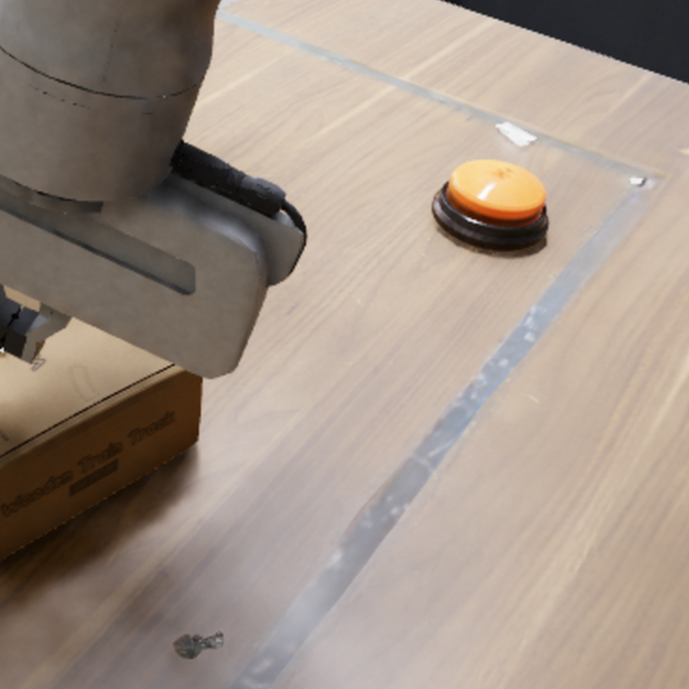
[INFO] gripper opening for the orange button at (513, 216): 0.084 m
